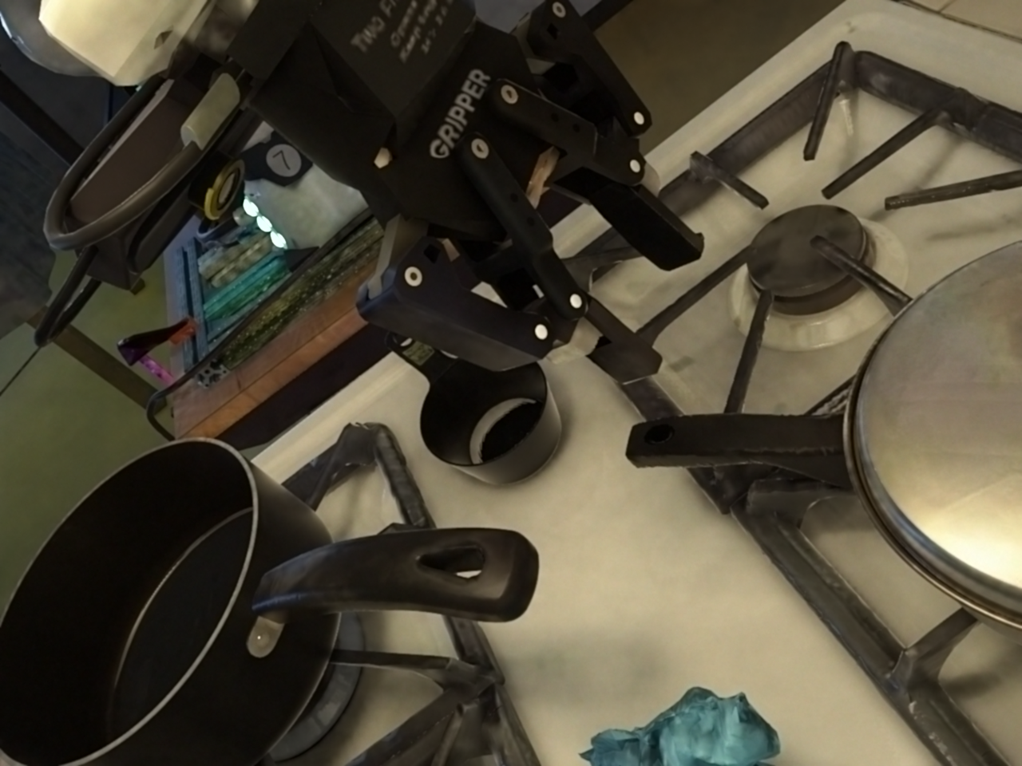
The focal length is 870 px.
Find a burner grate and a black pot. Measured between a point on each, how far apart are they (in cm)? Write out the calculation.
Burner grate: pixel (473, 658), depth ≈ 44.6 cm
Black pot: pixel (156, 570), depth ≈ 56.5 cm
Offset in the image plane ≈ 21.1 cm
Depth offset = 56.5 - 44.6 = 11.9 cm
Straight-line distance = sqrt(offset in the image plane^2 + depth offset^2) = sqrt(21.1^2 + 11.9^2) = 24.2 cm
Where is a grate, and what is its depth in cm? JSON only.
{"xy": [955, 742], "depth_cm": 31.9}
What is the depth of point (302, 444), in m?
0.63
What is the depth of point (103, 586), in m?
0.54
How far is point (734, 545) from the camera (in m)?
0.42
